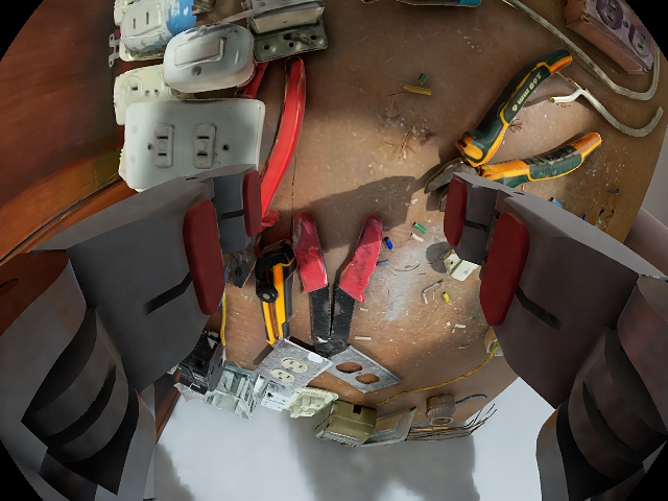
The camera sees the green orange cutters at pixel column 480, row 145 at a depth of 0.14 metres.
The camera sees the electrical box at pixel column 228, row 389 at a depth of 0.36 metres.
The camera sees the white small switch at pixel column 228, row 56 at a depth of 0.12 metres.
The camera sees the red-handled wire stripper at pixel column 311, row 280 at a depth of 0.24 metres.
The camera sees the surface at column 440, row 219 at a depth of 0.20 metres.
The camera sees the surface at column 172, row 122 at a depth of 0.15 metres.
